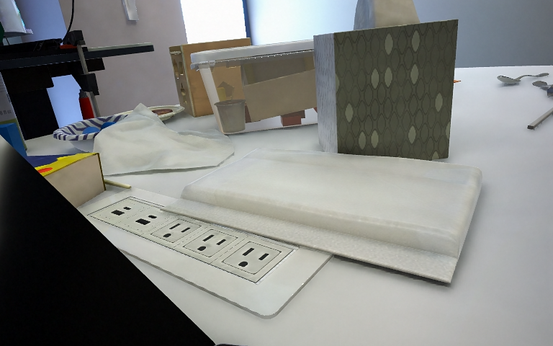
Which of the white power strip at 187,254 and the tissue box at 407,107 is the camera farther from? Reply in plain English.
It's the tissue box.
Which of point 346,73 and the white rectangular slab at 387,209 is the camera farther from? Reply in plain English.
It's point 346,73.
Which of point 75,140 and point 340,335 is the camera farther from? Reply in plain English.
It's point 75,140.
